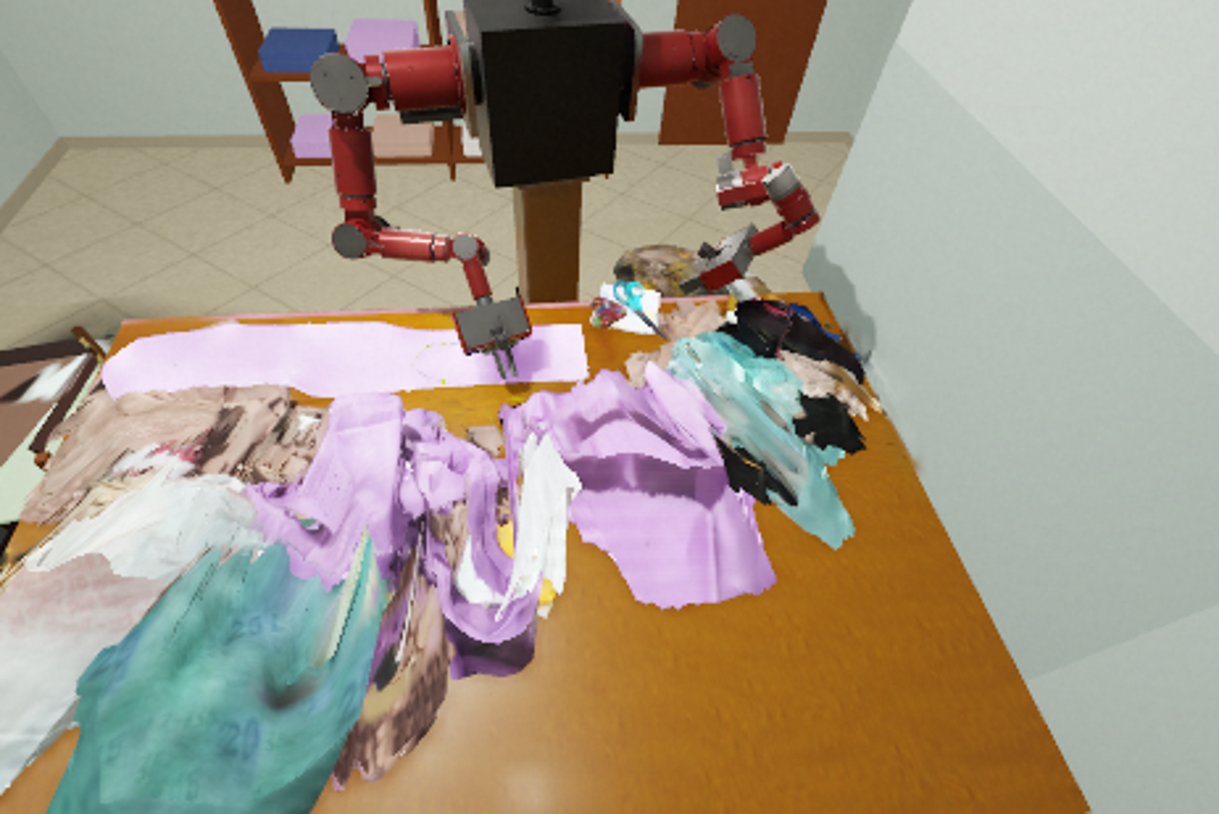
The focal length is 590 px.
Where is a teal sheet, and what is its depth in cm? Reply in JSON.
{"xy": [167, 728], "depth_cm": 78.3}
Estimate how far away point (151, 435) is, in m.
1.038
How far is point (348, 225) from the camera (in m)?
1.266
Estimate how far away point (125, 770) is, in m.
0.750
